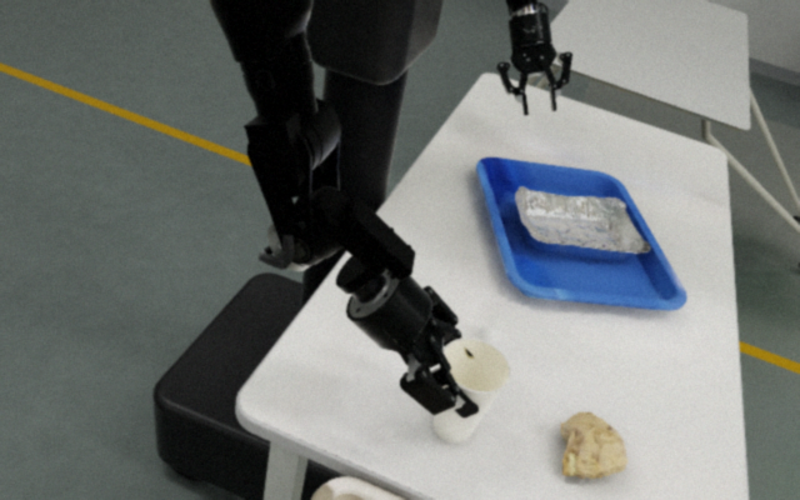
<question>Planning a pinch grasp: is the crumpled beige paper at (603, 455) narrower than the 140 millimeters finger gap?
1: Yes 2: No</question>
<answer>1: Yes</answer>
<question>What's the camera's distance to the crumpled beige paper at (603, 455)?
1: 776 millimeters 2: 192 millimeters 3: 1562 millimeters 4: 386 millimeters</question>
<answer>1: 776 millimeters</answer>
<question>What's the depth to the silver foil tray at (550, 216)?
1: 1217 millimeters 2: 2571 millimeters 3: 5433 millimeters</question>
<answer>1: 1217 millimeters</answer>
